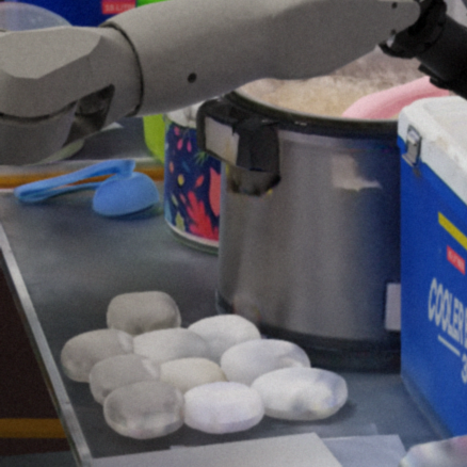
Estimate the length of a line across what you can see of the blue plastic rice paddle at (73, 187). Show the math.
Actual size ~ 20.6 cm
Endpoints: (14, 187), (156, 187)
Size in the image = 156 - 14 = 142 px
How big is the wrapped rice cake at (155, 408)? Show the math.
Actual size ~ 9.3 cm
Endpoints: (104, 414), (185, 406)
Size in the image = sqrt((185 - 104)**2 + (414 - 406)**2) = 81 px
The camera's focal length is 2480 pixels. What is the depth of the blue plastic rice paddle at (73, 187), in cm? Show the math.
Distance from the camera = focal length * actual size / size in the image = 2480 * 20.6 / 142 = 359.8 cm
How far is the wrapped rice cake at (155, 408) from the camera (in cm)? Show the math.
Distance from the camera = focal length * actual size / size in the image = 2480 * 9.3 / 81 = 284.7 cm
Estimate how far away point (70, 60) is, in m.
2.273
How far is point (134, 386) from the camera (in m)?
2.856
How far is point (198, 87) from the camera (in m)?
2.371
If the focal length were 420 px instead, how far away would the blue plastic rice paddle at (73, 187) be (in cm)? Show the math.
Distance from the camera = focal length * actual size / size in the image = 420 * 20.6 / 142 = 60.9 cm
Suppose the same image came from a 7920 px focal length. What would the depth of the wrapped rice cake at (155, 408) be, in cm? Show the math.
Distance from the camera = focal length * actual size / size in the image = 7920 * 9.3 / 81 = 909.3 cm
